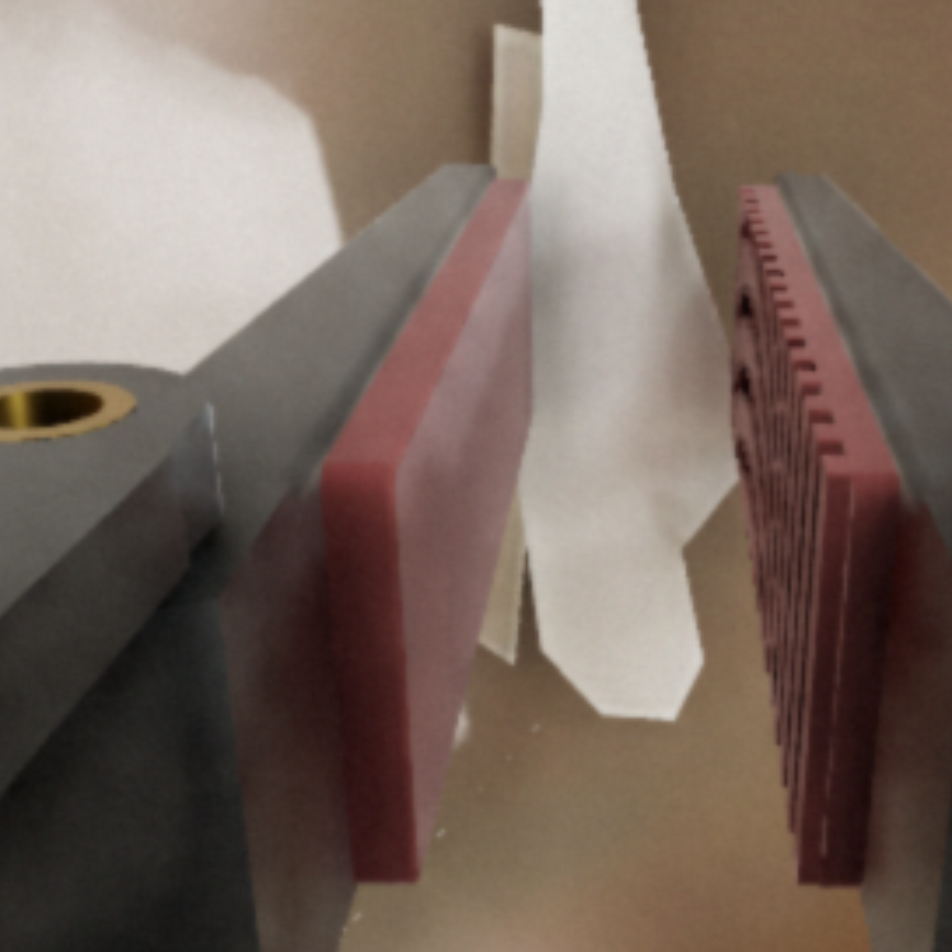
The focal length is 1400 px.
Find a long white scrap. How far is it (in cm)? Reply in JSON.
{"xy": [607, 239], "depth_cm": 12.2}
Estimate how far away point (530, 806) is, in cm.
18.7
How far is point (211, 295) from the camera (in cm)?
16.1
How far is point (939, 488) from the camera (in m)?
0.055
